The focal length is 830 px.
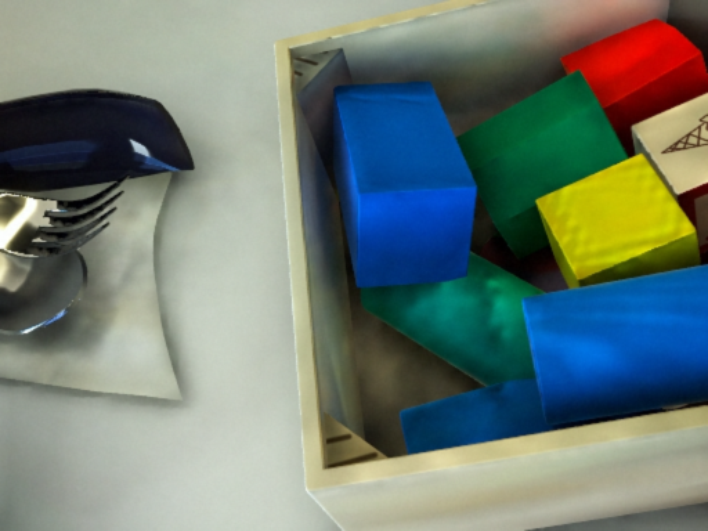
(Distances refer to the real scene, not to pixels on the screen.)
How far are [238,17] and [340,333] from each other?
0.552 feet

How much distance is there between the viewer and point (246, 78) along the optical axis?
31.8 centimetres

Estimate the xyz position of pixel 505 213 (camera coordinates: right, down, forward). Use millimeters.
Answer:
(40, -14, 222)

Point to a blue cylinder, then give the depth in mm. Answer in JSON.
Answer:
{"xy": [629, 357], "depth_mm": 173}

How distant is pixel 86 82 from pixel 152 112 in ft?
0.26

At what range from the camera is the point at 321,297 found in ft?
0.68

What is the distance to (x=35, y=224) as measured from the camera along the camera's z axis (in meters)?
0.28

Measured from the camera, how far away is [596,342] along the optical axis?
0.17 metres

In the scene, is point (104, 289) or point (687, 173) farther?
point (104, 289)

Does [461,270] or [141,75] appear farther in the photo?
[141,75]

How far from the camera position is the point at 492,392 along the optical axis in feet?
0.67

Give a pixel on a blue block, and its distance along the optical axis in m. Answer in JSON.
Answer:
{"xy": [396, 174], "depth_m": 0.204}

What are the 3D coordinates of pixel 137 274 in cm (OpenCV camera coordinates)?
(-7.2, 0.3, 27.9)

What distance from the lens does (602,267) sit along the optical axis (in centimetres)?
19.5

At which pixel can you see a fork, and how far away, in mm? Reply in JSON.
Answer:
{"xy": [14, 213], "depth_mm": 286}

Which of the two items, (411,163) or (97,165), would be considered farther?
(97,165)

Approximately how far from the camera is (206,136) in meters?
0.31

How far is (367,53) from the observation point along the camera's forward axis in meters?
0.24

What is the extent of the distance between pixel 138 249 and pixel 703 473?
0.19m

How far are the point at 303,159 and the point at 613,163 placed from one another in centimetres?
8.0

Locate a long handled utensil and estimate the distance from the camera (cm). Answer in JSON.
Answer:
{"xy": [107, 133], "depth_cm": 29.6}
